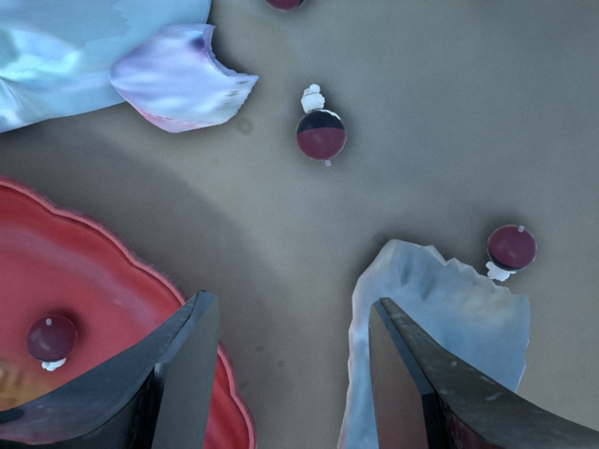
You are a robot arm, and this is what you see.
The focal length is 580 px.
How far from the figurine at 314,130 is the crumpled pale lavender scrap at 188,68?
53 mm
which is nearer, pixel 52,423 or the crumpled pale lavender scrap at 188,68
pixel 52,423
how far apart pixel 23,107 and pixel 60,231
50 mm
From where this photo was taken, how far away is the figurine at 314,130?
225 mm
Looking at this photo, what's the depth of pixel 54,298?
256 mm
